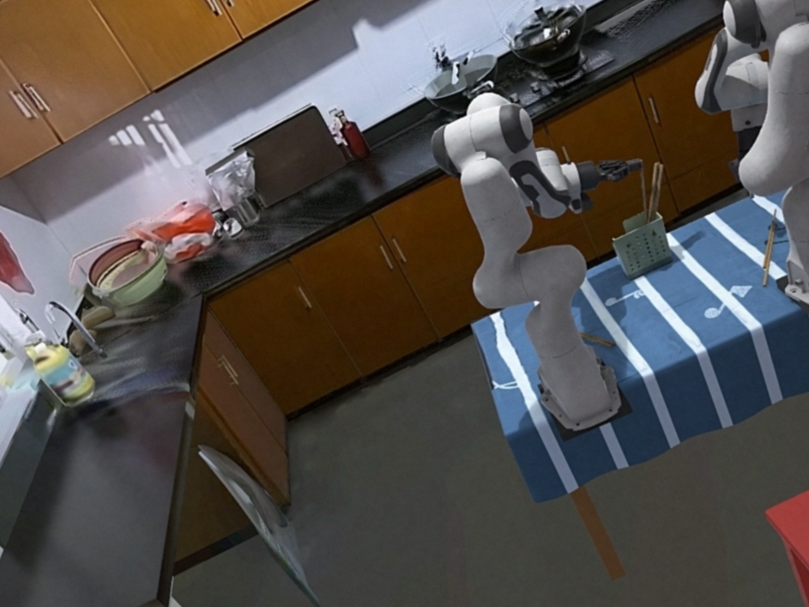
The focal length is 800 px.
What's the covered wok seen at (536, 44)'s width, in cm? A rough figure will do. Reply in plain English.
About 22 cm, judging by the image.

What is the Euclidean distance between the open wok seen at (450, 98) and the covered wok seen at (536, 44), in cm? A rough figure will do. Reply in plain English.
Estimated: 40 cm.

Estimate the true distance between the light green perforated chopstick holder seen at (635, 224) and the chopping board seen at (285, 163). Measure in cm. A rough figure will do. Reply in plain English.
approx 191 cm

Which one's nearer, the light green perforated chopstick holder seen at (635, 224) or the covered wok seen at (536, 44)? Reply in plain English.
The light green perforated chopstick holder.

